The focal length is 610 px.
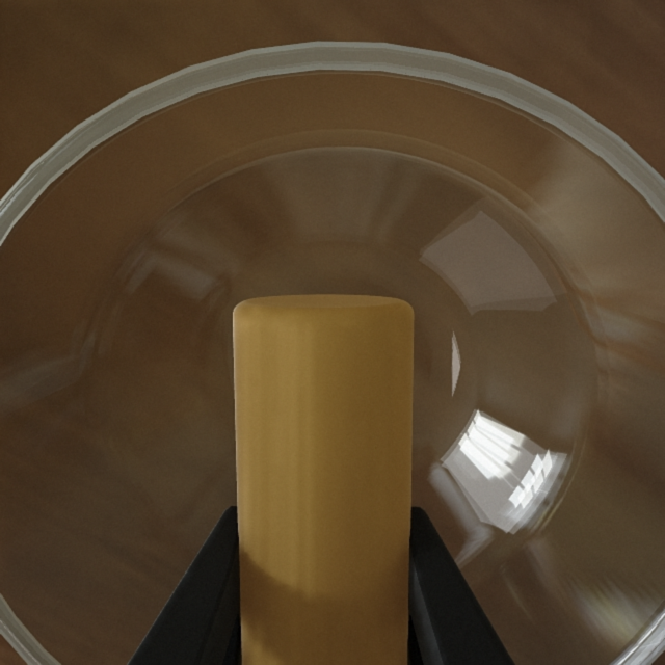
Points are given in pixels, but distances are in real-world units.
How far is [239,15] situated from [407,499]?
100mm

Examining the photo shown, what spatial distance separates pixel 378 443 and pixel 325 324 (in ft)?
0.06

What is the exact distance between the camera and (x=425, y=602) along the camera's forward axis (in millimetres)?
73

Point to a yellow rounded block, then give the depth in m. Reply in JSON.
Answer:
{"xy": [344, 500], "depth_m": 0.075}

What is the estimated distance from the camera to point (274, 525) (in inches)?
3.04

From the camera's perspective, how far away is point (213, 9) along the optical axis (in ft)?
0.40

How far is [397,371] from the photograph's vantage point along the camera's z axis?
7.7 cm

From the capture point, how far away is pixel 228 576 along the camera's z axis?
0.253 feet

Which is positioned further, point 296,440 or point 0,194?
point 0,194

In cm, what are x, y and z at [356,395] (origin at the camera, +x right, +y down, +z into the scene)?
(0.3, 0.8, 7.4)

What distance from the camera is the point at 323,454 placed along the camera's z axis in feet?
0.24

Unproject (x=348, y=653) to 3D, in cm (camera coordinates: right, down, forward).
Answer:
(0.2, 4.1, 7.8)

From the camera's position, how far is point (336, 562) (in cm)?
7.6

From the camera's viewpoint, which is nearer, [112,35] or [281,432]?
[281,432]

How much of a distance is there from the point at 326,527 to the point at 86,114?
102 mm

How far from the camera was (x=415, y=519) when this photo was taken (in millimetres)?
90

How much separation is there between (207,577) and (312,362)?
0.101 ft
